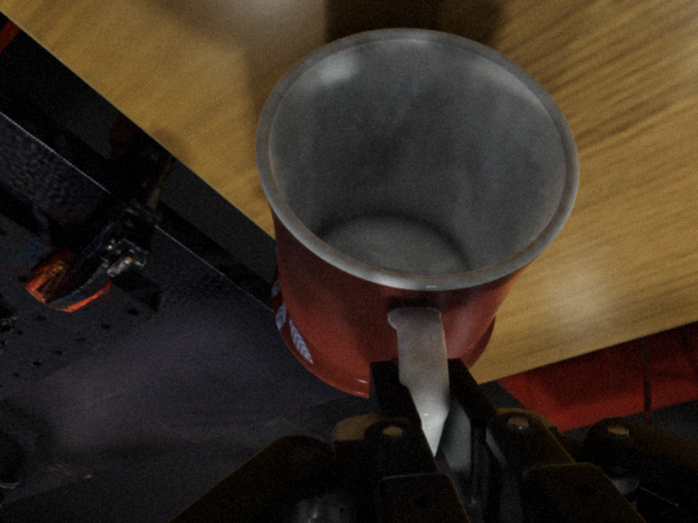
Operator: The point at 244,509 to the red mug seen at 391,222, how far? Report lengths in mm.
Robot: The distance is about 186 mm.
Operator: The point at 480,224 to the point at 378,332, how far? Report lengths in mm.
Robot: The distance is about 75 mm.
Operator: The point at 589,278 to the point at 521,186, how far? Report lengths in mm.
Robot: The distance is about 138 mm.
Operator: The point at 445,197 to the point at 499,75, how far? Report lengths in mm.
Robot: The distance is about 61 mm.
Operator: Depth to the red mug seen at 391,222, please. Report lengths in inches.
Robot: Approximately 10.8 in.
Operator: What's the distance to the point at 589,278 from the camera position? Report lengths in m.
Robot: 0.327 m, roughly.
